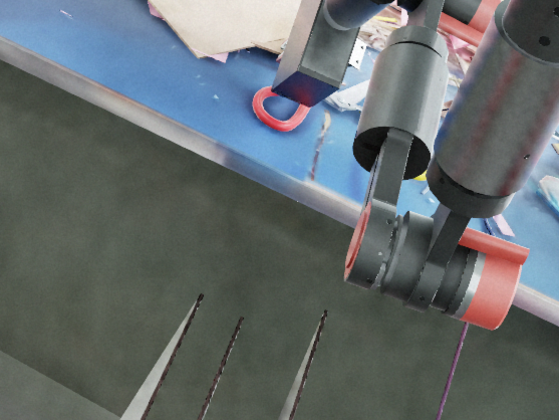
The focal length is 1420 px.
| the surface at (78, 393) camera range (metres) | 2.20 |
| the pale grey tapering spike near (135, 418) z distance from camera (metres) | 1.71 |
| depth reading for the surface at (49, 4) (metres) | 1.36 |
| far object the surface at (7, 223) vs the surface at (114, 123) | surface at (114, 123) |
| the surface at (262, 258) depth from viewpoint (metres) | 2.71 |
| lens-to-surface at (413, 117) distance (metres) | 1.05 |
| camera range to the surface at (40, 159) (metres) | 2.65 |
